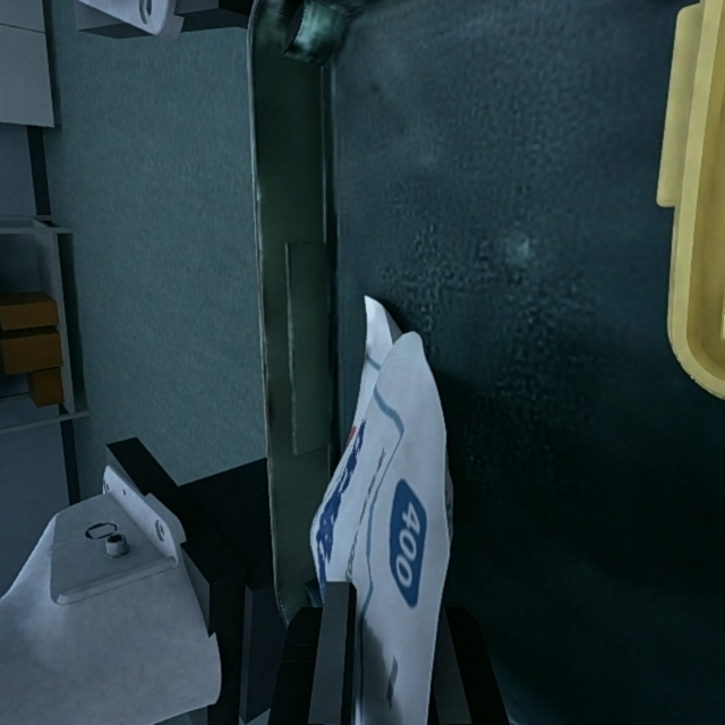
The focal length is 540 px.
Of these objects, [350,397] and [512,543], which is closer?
[512,543]

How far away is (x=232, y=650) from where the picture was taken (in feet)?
1.317

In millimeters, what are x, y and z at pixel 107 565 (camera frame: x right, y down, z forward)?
(-183, 146, 387)

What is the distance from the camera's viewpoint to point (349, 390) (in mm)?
246

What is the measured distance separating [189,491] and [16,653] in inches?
6.53

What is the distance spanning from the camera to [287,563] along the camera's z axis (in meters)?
0.262

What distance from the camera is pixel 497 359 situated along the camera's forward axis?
18.4cm

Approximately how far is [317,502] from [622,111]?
0.206m

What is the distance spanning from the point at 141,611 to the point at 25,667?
6.9cm

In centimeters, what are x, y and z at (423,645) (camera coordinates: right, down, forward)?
(0.9, 4.2, 8.0)

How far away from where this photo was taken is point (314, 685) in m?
0.089

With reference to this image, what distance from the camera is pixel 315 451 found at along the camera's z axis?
0.260 metres

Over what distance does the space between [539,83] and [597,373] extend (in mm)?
86

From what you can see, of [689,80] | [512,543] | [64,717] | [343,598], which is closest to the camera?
[689,80]

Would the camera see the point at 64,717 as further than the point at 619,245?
Yes

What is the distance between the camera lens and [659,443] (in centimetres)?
14.8

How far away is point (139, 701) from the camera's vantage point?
14.12 inches

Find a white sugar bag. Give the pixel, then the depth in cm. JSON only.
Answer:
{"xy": [385, 535], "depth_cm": 9.7}
